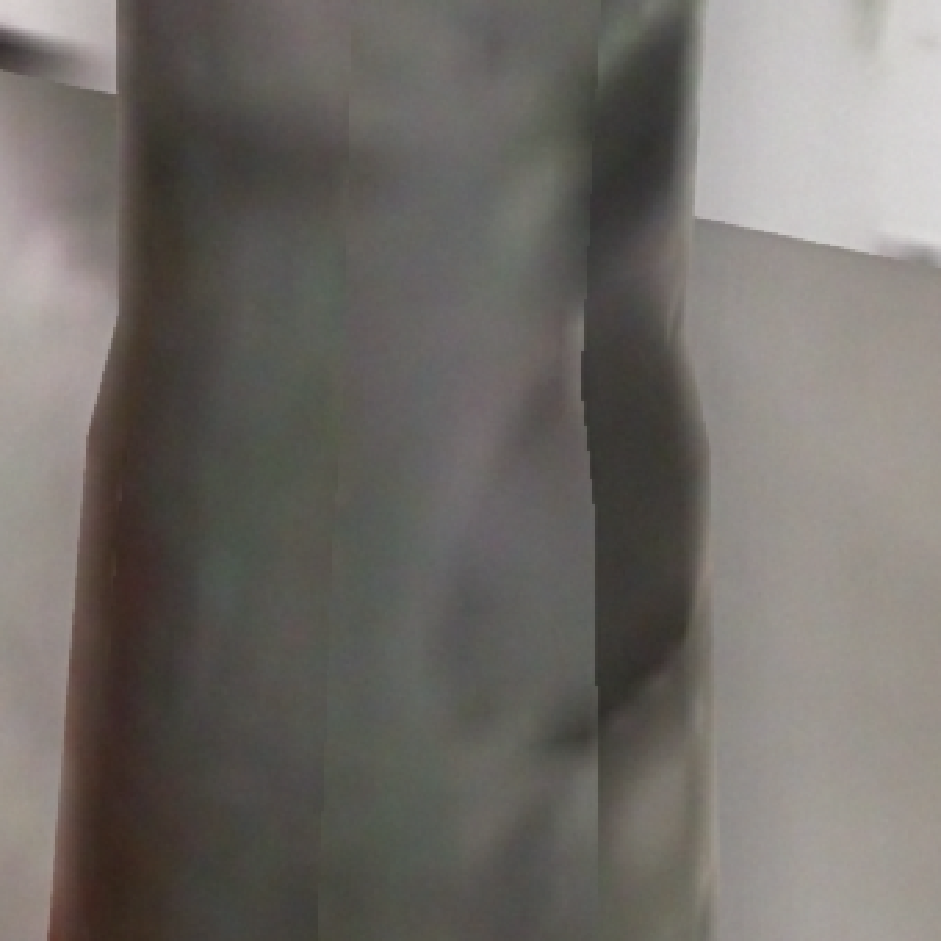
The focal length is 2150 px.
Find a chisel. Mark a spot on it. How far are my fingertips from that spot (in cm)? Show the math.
Where the fingertips would meet: at (552, 579), depth ≈ 7.3 cm
Chisel: at (388, 809), depth ≈ 9.2 cm
Ahead = object depth - fingertip depth = 9.2 - 7.3 = 1.9 cm
Right of the fingertips ≈ -0.5 cm
Down from the fingertips ≈ 1.3 cm
Distance = sqrt(ahead^2 + right^2 + down^2) = sqrt(1.9^2 + (-0.5)^2 + 1.3^2) = 2.4 cm
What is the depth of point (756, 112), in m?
0.113
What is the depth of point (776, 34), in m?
0.112
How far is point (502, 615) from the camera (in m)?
0.091
